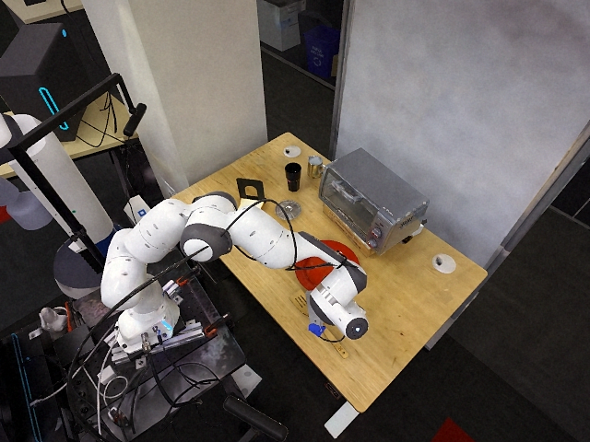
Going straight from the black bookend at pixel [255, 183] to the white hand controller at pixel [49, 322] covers 0.9 meters.
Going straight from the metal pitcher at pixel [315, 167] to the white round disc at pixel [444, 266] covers 0.7 meters.
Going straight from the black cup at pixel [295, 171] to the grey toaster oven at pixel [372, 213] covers 0.5 meters.
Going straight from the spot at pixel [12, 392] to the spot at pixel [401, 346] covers 1.2 meters.
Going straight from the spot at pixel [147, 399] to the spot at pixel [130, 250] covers 0.6 meters.
